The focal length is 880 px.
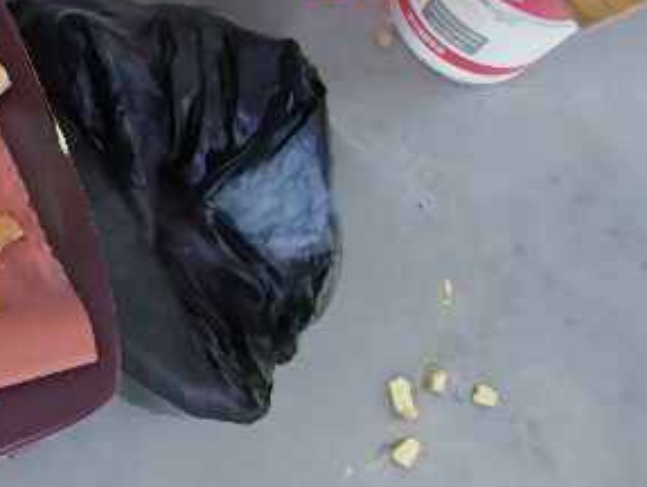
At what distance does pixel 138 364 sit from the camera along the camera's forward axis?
0.859 m

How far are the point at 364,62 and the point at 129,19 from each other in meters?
0.427

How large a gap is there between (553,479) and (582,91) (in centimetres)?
61.0

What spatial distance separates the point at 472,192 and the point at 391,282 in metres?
0.201

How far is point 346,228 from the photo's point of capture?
1.189 m

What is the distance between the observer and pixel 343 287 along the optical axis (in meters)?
1.157

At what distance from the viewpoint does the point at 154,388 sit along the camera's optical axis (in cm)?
86.7

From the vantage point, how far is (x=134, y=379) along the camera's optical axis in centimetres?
87.1

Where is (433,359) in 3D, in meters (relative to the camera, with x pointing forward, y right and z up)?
(1.170, 0.140, -0.150)

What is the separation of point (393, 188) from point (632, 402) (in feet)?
1.424

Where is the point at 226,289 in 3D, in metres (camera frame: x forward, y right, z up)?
(0.917, -0.102, -0.048)

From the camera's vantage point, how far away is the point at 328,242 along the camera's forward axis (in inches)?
36.27

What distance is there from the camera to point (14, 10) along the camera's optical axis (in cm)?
100.2

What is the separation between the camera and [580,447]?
120.7cm

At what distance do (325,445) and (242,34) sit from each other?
1.623ft

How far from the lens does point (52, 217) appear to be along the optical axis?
23.56 inches

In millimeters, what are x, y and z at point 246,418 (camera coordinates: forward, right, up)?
(884, -78, -175)
